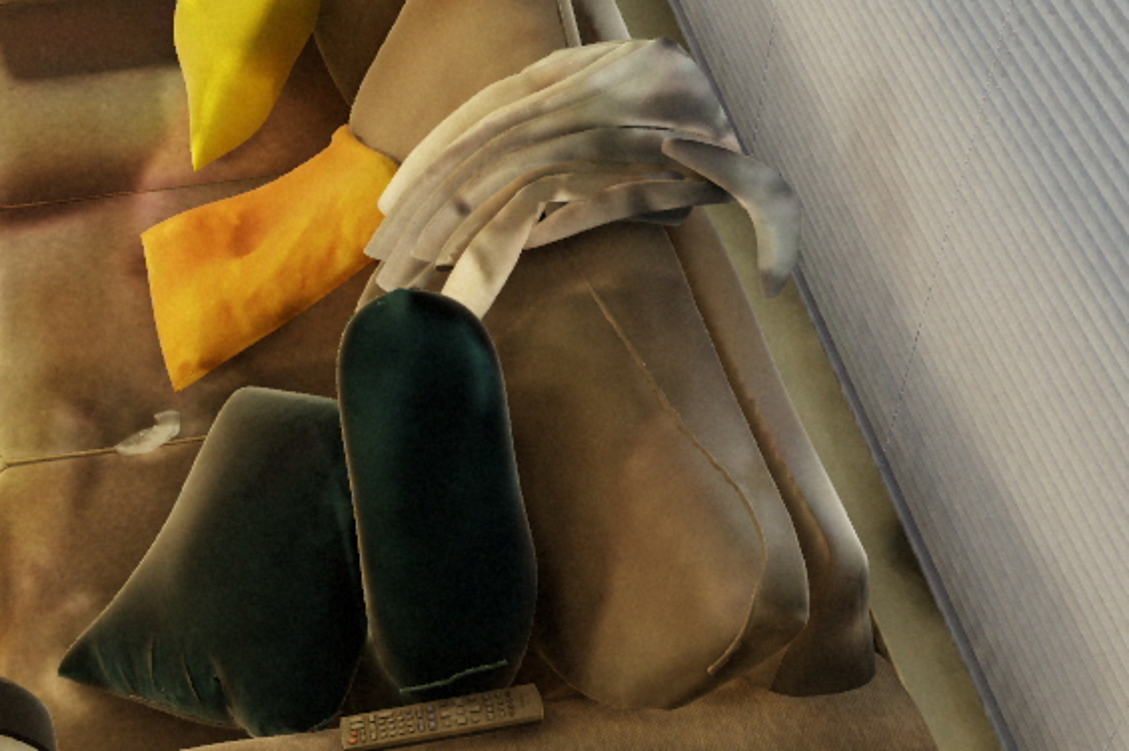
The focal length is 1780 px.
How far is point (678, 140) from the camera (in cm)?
188.0
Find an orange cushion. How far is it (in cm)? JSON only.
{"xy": [248, 242], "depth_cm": 234.1}
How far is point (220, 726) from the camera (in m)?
1.869
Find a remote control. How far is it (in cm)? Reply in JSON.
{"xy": [456, 726], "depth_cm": 166.8}
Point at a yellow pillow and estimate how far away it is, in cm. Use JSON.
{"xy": [252, 48], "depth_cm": 243.0}
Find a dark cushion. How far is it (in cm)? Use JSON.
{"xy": [432, 484], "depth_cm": 170.1}
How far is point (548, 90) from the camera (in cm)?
193.1
